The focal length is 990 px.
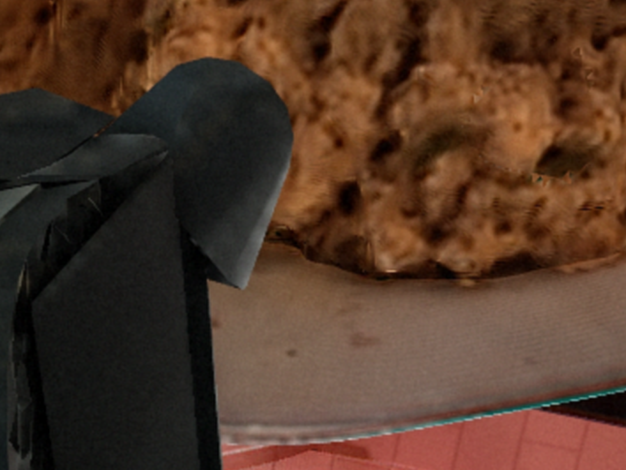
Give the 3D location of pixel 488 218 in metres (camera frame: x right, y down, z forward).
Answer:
(0.031, -0.003, 0.172)

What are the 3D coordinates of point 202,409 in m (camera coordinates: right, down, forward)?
(-0.007, 0.011, 0.067)

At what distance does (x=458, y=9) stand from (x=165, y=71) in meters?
0.05

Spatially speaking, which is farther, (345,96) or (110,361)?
(345,96)

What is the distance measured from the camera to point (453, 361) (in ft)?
0.50

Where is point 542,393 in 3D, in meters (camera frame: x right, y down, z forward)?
(0.032, 0.022, 0.137)

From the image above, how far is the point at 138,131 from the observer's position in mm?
61

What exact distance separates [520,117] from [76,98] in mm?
101

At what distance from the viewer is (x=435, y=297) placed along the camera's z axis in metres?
0.18

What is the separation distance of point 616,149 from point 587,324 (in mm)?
32

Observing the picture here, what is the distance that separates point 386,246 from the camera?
18.2 cm

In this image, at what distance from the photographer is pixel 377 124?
0.17 m

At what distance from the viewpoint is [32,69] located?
0.717 ft

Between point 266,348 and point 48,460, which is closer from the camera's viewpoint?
point 48,460

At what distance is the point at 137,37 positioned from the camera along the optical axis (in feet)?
0.63

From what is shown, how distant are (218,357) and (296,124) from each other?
0.142ft

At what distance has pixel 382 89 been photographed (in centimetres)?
17.2

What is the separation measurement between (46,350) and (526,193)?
0.13m

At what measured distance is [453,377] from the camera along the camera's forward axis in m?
0.15

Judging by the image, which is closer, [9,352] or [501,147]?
[9,352]

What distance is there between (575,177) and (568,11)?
28 millimetres
